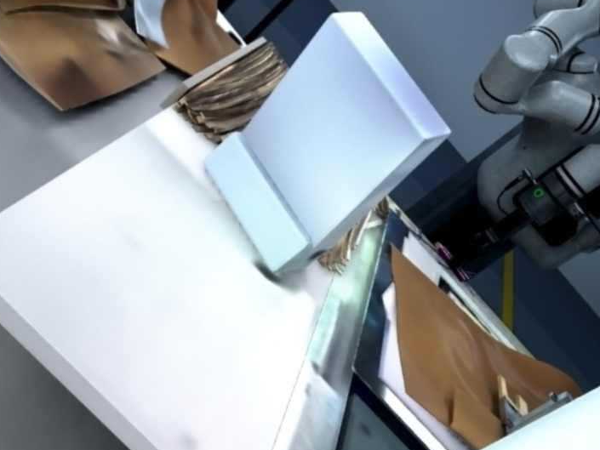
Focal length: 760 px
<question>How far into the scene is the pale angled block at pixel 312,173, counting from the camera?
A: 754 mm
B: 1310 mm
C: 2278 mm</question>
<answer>A</answer>
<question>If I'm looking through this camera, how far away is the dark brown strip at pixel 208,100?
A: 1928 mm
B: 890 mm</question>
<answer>B</answer>
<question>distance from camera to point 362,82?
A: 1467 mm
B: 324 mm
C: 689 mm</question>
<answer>C</answer>
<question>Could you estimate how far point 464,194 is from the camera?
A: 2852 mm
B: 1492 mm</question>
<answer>B</answer>
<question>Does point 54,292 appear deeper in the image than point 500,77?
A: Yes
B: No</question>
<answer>B</answer>
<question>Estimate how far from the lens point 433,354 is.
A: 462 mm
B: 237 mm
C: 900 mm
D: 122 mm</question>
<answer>C</answer>
